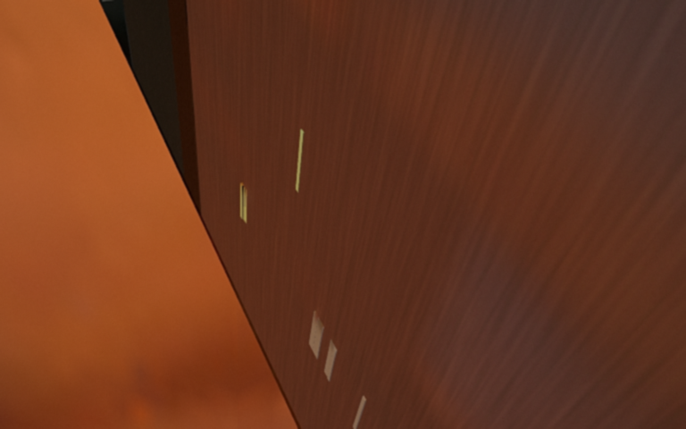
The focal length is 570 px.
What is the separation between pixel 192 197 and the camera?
11.039 ft

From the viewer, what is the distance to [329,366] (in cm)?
193.0

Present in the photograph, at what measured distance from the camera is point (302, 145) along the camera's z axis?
1.631 m

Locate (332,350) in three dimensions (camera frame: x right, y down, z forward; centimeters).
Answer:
(-3.3, 44.1, 185.5)

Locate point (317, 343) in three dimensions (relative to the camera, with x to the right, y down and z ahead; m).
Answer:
(-0.088, 0.444, 1.970)

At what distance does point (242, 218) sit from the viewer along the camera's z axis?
7.978 ft

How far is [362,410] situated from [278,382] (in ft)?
3.141

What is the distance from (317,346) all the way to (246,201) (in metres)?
0.691

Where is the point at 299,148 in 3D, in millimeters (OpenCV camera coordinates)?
(-125, -190, 1655)

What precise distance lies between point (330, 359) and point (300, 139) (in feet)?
2.459

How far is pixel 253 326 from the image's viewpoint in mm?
2811

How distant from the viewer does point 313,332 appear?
198.1 centimetres

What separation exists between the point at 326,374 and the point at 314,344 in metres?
0.110

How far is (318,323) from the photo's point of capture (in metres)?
1.907

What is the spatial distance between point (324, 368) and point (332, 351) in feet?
0.499

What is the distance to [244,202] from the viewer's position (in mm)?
2353

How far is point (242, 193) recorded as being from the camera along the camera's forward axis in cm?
232.6
